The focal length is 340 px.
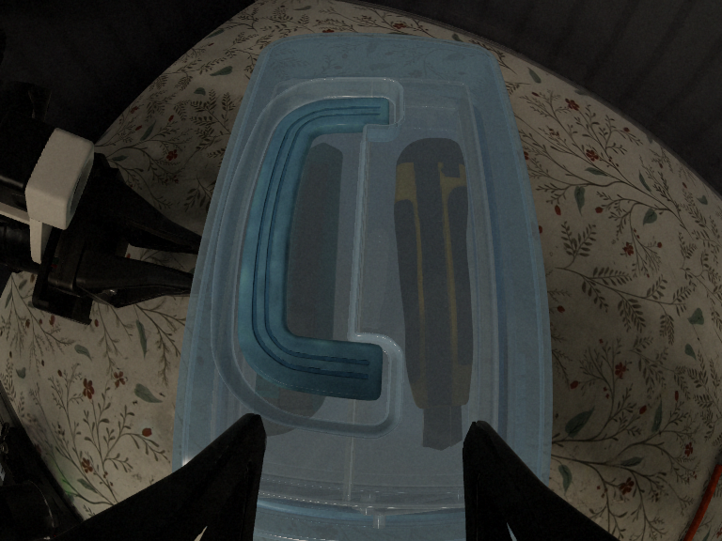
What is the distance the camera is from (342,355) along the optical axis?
10.8 cm

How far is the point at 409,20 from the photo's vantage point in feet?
1.189

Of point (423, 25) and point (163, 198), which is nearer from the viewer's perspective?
point (163, 198)

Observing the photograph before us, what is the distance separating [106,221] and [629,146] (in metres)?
0.499

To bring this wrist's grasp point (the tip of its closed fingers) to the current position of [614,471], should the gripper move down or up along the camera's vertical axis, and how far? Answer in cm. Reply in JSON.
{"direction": "down", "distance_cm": 11.7}

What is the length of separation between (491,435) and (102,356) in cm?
31.9

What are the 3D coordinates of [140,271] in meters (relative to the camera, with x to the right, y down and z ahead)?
(-0.123, 0.001, 0.159)

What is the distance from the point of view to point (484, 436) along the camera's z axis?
0.251 ft

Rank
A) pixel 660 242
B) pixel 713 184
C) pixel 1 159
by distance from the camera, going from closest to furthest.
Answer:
pixel 1 159
pixel 660 242
pixel 713 184

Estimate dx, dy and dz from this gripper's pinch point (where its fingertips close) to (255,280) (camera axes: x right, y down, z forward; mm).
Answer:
(-40, -47, 26)

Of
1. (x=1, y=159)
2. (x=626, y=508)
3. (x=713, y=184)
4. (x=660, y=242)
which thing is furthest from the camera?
(x=713, y=184)

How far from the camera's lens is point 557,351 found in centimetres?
22.5

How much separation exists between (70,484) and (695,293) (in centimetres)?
67.1

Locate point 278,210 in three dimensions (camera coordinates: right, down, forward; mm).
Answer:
(-32, -23, 126)

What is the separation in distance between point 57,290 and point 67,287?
15 mm

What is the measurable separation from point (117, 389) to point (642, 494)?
477mm

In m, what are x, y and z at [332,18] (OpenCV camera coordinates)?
(-0.039, -0.347, 0.370)

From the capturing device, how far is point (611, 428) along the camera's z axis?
0.655 feet

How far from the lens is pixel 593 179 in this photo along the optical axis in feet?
0.891

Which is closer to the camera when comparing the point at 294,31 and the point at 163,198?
the point at 163,198

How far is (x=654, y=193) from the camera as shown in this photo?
26.5 centimetres

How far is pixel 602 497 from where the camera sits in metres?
0.181

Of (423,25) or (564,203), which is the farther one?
(423,25)

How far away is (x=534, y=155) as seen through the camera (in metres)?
0.282

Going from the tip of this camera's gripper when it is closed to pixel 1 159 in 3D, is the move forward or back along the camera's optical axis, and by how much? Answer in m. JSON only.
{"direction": "back", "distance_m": 0.026}

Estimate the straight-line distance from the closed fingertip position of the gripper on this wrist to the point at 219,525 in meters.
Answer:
0.052

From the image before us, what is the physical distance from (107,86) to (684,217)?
0.766 m
